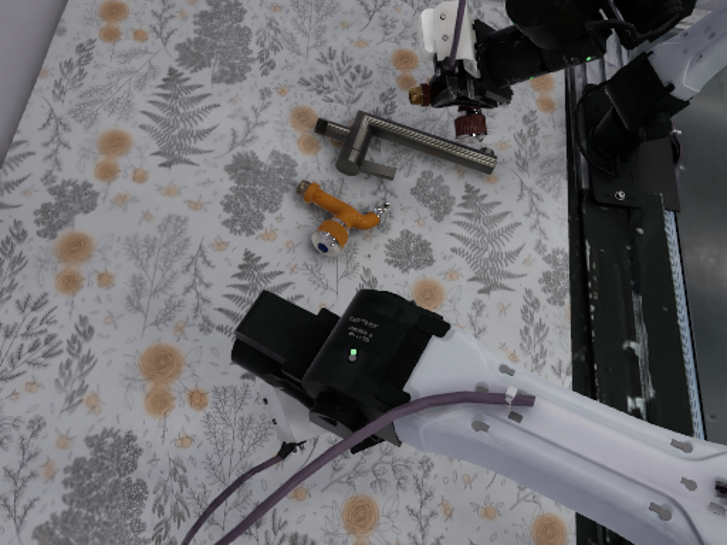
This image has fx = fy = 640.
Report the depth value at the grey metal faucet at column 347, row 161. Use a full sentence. The range from the camera to the grey metal faucet at column 347, row 161 is 794 mm.
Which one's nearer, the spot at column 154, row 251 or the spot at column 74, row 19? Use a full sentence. Between the spot at column 74, row 19 and the spot at column 154, row 251, the nearer to the camera turns out to be the spot at column 154, row 251.
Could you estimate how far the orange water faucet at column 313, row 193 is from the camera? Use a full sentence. The z-distance from the camera to the orange water faucet at column 313, row 193 is 777 mm.
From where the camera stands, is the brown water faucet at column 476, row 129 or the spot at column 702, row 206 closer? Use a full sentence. In this photo, of the brown water faucet at column 476, row 129 and the spot at column 702, row 206, the one closer to the camera is the brown water faucet at column 476, row 129.
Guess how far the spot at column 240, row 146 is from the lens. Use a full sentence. The distance from the camera to the spot at column 240, row 146 comes out to 818 mm.
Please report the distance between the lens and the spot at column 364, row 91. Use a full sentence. Relative to the camera, the spot at column 364, row 91 sits at a depth of 881 mm.
